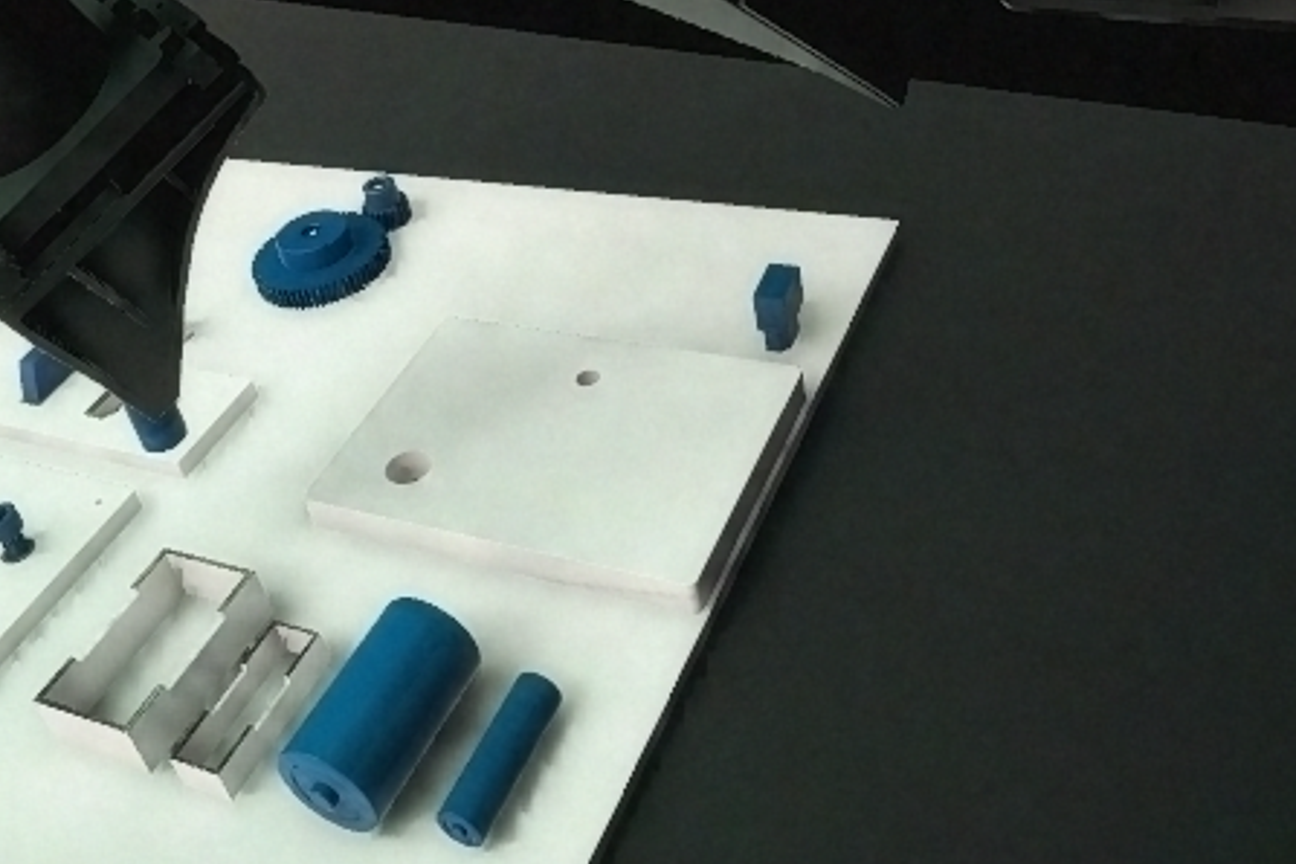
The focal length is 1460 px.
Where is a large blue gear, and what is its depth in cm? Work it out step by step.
Pixel: (352, 244)
Endpoints: (254, 281), (388, 236)
Span in pixels = sqrt((388 - 254)**2 + (281 - 236)**2) = 141 px
Actual span ~ 6.2 cm
Distance = focal length * actual span / span in pixels = 1460 * 6.2 / 141 = 64.2 cm
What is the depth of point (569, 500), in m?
0.485
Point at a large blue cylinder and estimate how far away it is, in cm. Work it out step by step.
Pixel: (363, 763)
Endpoints: (315, 811), (443, 611)
Span in pixels = sqrt((443 - 315)**2 + (811 - 611)**2) = 237 px
Actual span ~ 6.5 cm
Distance = focal length * actual span / span in pixels = 1460 * 6.5 / 237 = 40.0 cm
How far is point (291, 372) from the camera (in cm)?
59.8
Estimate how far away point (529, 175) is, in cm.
70.1
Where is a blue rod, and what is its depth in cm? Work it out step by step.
Pixel: (485, 769)
Endpoints: (454, 840), (544, 676)
Span in pixels = sqrt((544 - 454)**2 + (840 - 676)**2) = 187 px
Actual span ~ 5.2 cm
Distance = focal length * actual span / span in pixels = 1460 * 5.2 / 187 = 40.6 cm
